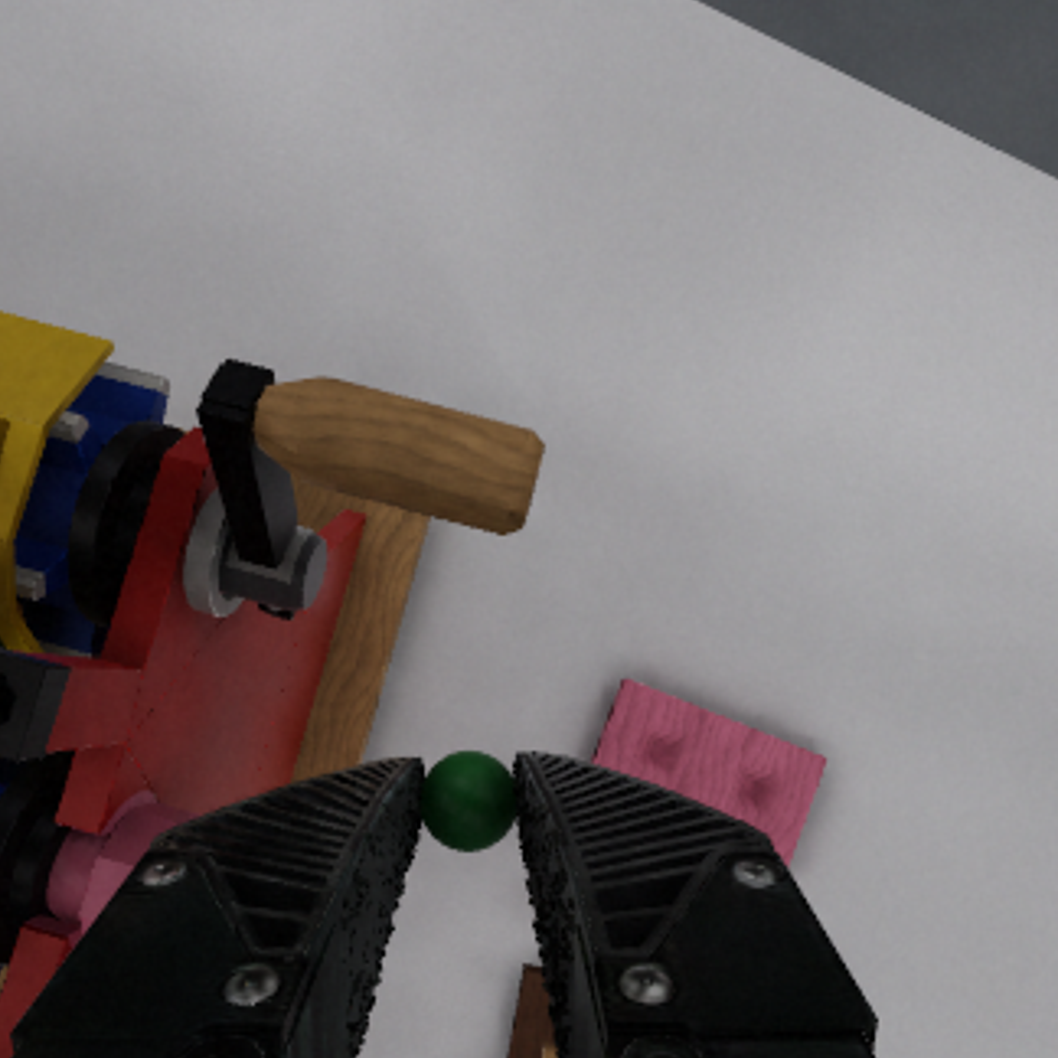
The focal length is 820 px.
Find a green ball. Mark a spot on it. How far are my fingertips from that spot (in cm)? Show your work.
Where the fingertips would meet: at (469, 785), depth ≈ 15.0 cm
Green ball: at (455, 788), depth ≈ 14.0 cm
Forward = object depth - fingertip depth = 14.0 - 15.0 = -1.0 cm
Right of the fingertips ≈ -0.2 cm
Down from the fingertips ≈ -0.1 cm
Distance = √(forward² + right² + down²) = √((-1.0)² + (-0.2)² + (-0.1)²) = 1.0 cm
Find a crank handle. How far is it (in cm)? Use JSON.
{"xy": [390, 471], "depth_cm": 14.2}
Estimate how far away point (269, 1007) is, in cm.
7.6
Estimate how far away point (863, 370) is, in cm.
36.2
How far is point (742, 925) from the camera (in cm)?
8.8
